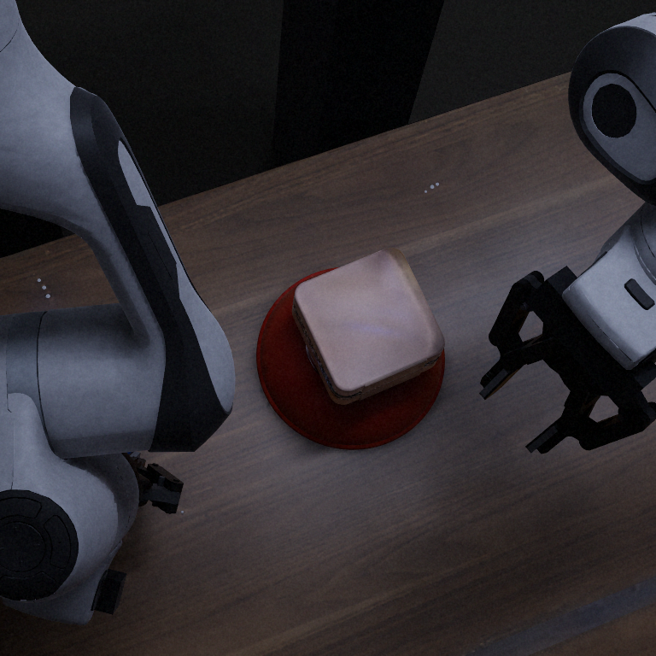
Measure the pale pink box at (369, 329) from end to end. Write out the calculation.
Actual size: about 10.6 cm
Endpoints: (340, 266), (395, 385)
Size in pixels = sqrt((395 - 340)^2 + (385 - 266)^2) = 131 px
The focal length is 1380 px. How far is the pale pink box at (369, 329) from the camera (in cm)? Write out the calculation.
Distance from the camera = focal length * actual size / size in pixels = 1380 * 10.6 / 131 = 111.7 cm
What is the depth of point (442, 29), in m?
2.278
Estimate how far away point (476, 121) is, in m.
1.278
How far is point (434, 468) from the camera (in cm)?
118.3
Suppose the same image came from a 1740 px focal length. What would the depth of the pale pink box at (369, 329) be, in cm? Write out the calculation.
Distance from the camera = focal length * actual size / size in pixels = 1740 * 10.6 / 131 = 140.8 cm
